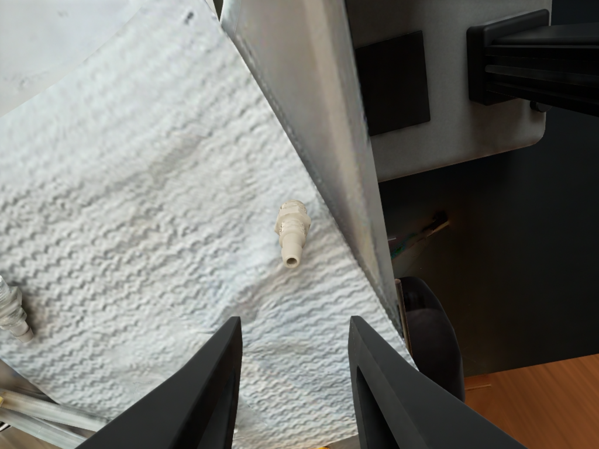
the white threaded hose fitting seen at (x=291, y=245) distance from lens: 132 mm
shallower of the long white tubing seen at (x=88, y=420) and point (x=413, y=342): the long white tubing seen at (x=88, y=420)
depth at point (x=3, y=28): 279 mm
